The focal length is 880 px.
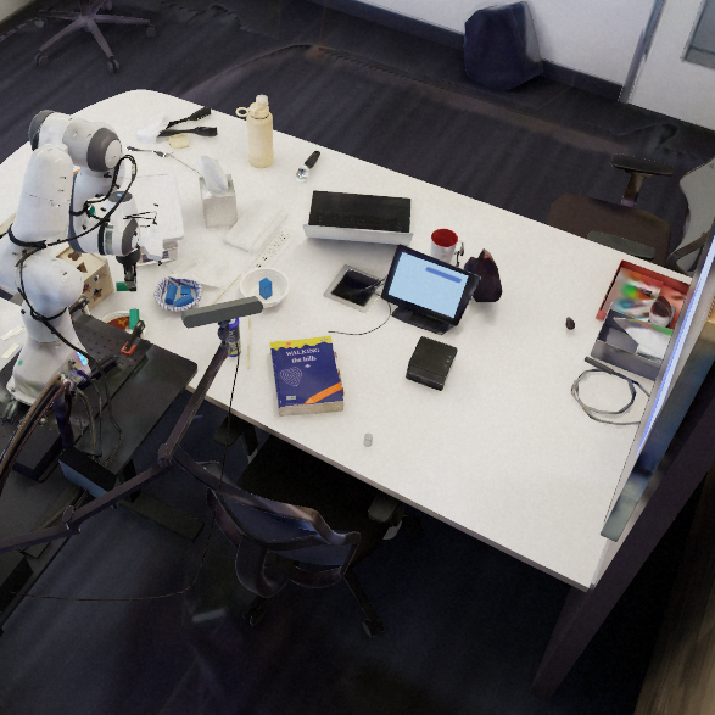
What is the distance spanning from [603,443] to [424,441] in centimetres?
50.6

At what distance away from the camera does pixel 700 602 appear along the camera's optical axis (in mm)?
2518

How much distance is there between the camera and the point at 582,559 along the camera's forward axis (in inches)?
89.14

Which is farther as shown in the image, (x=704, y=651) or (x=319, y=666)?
(x=319, y=666)

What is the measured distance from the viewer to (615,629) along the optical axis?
9.642 feet

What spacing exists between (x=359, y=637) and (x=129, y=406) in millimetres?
1139

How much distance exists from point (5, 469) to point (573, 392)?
1562 millimetres

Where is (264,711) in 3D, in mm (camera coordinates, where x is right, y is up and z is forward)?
(-284, -1087, 2711)

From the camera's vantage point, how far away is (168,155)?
10.367 ft

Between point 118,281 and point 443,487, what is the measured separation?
1.15 metres

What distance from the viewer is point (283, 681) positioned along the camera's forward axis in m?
2.77

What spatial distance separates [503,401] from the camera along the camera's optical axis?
2.56 metres

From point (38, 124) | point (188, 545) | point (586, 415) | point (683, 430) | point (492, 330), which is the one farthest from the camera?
point (188, 545)

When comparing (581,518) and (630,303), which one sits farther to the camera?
(630,303)

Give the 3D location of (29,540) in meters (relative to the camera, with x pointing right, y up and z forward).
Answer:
(-0.627, -0.350, 1.683)

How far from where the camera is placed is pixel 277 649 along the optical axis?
283.2cm

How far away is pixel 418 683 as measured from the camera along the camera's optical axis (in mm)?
2790
